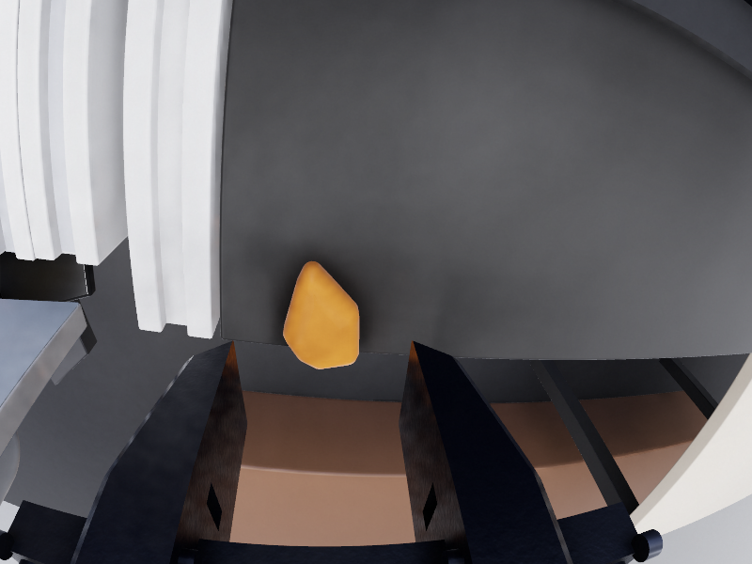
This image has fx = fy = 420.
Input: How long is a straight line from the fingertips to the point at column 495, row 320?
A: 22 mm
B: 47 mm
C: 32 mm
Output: B
